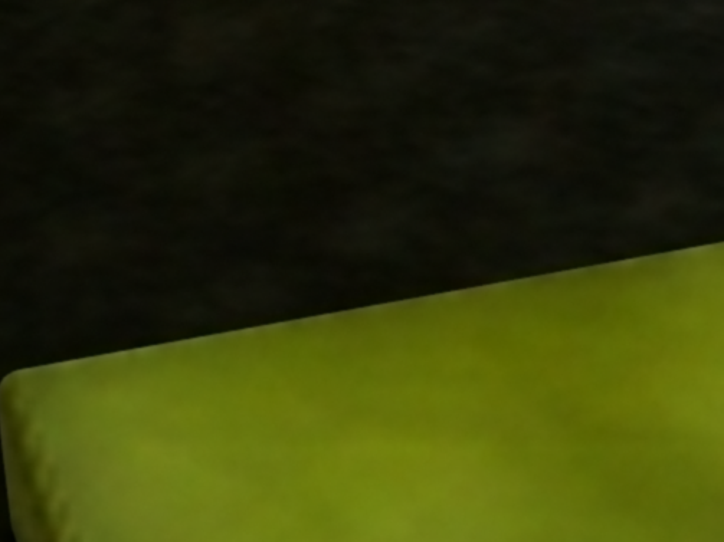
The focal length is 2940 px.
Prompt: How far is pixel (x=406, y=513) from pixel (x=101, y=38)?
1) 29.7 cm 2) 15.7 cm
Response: 2) 15.7 cm

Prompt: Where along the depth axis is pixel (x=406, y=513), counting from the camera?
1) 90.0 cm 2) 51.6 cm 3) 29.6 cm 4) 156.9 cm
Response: 3) 29.6 cm

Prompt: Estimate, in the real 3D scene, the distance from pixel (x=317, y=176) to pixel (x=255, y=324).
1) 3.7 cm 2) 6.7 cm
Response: 1) 3.7 cm

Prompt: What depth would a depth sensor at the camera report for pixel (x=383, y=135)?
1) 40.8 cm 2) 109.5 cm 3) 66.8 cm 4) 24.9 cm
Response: 1) 40.8 cm

